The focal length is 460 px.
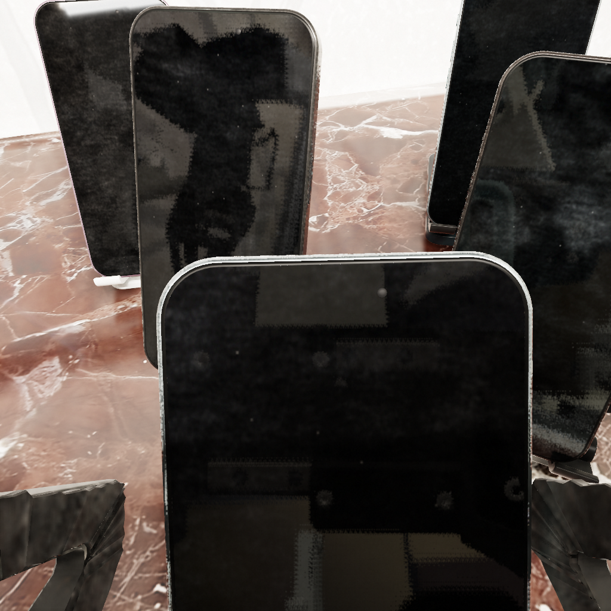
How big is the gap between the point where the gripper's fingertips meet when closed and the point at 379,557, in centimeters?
1.4

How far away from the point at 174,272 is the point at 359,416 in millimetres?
130

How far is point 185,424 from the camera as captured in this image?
8.7 cm

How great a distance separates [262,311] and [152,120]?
4.93 inches

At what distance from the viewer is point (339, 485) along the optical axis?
0.288 ft

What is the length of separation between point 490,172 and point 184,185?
0.378 ft

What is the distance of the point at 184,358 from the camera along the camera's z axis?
0.284 feet

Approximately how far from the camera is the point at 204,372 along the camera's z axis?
0.285 feet

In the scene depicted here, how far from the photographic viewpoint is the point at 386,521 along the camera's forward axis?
0.088m

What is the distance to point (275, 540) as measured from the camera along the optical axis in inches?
3.48

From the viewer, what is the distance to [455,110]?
0.902 ft

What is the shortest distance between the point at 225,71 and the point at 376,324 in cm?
12.4

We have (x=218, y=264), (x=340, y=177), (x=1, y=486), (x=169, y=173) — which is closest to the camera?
(x=218, y=264)

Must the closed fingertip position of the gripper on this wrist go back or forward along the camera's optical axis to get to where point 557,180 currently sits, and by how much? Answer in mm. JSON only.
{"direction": "forward", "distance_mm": 62}

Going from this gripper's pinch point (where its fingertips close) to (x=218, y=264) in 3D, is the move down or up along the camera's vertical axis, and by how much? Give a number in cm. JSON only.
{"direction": "up", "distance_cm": 5.1}

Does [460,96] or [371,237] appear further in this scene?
[371,237]

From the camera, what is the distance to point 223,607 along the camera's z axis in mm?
89

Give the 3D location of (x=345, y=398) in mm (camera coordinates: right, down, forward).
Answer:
(7, 18, 87)

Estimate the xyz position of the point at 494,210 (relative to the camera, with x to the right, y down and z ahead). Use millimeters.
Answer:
(69, -35, 169)

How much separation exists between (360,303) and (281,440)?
0.098 ft

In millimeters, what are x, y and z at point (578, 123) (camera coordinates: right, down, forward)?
(90, -60, 151)

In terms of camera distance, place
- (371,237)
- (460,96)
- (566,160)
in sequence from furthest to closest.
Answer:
(371,237)
(460,96)
(566,160)

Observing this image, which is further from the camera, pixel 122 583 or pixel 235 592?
pixel 122 583

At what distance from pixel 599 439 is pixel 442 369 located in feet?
0.598

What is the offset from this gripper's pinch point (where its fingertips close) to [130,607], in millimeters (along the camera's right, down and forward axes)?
(-71, 73, 79)

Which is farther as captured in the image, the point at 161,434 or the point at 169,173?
the point at 169,173

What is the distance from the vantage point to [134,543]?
0.631 feet
